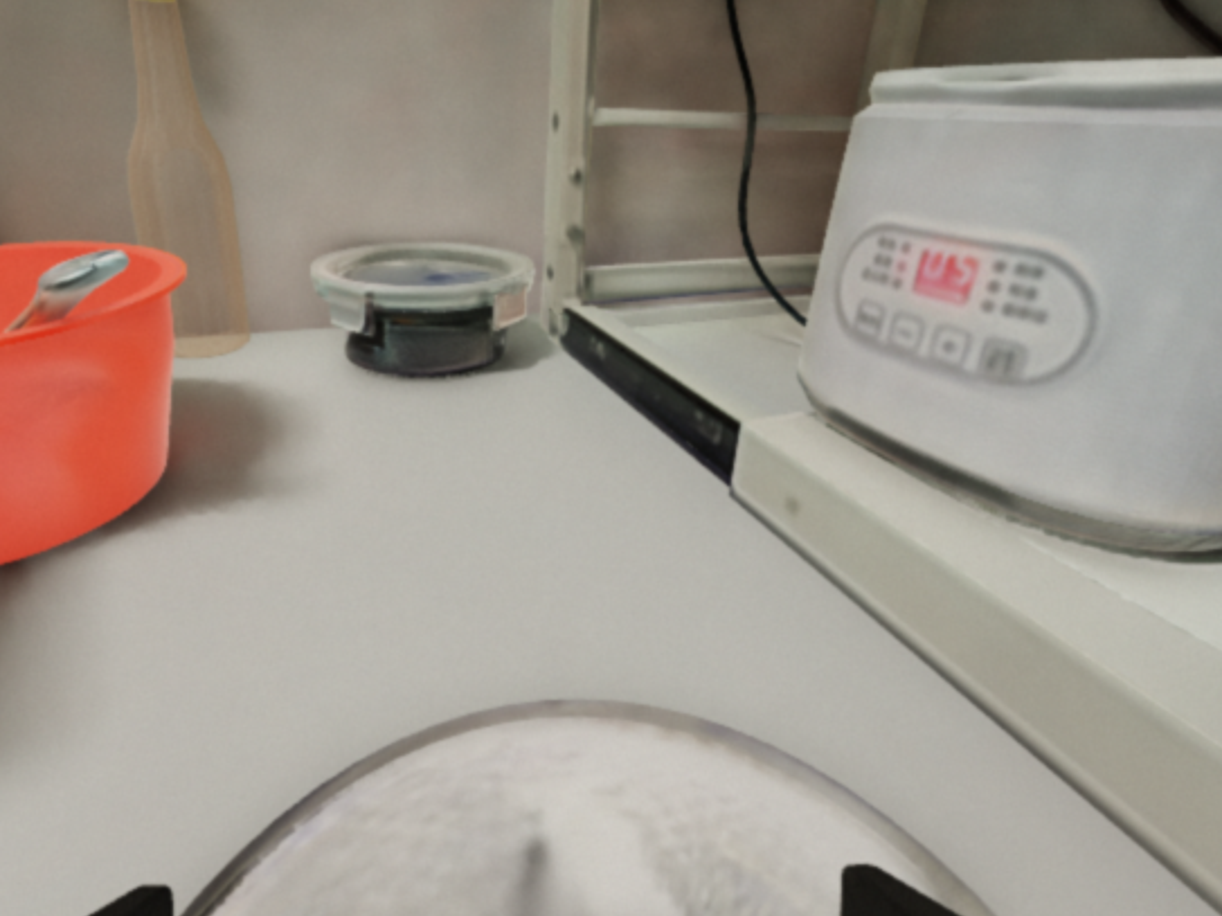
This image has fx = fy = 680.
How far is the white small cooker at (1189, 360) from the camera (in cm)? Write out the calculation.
Actual size ≈ 14.5 cm
Edge pixels: (1188, 58), (1191, 551)
Size in pixels = √((1191 - 1188)² + (551 - 58)²) = 493 px
Distance from the camera = focal length × actual size / size in pixels = 680 × 14.5 / 493 = 20.0 cm
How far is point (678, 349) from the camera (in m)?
0.510
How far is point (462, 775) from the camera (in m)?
0.148
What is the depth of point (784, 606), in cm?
24.6
